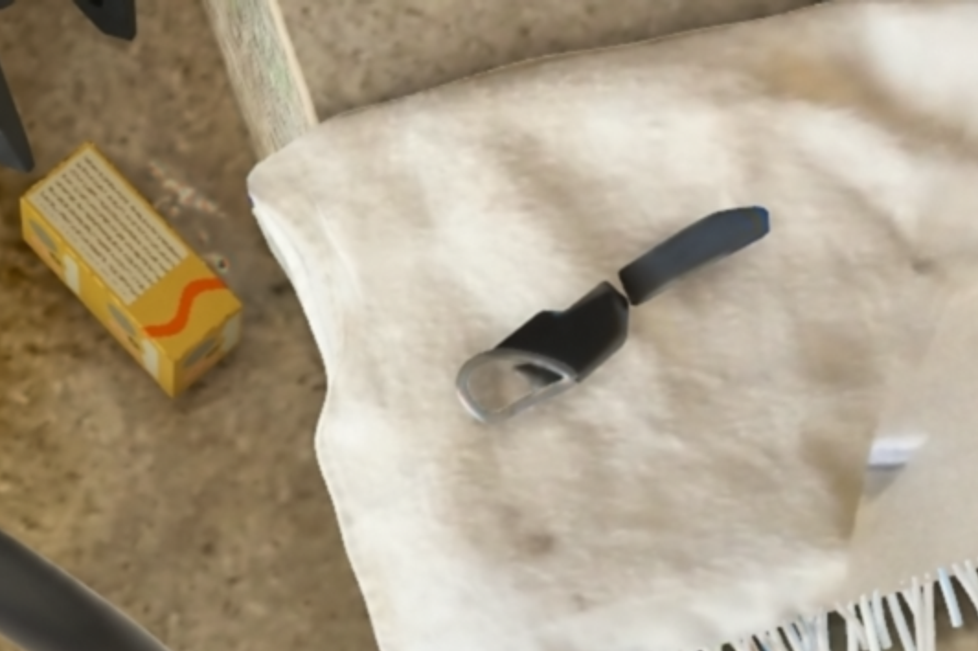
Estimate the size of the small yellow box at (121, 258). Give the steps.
Physical span ≈ 8.5 cm
Edges: (45, 176), (216, 360)
Apparent span = √((216 − 45)² + (360 − 176)²) = 251 px
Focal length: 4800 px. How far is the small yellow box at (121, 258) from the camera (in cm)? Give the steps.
Depth = focal length × physical span ÷ apparent span = 4800 × 8.5 ÷ 251 = 162.5 cm
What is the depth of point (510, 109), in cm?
149.9
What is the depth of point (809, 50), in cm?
151.2
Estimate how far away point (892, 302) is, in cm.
150.2
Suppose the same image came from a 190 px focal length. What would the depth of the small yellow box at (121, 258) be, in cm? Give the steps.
Depth = focal length × physical span ÷ apparent span = 190 × 8.5 ÷ 251 = 6.4 cm
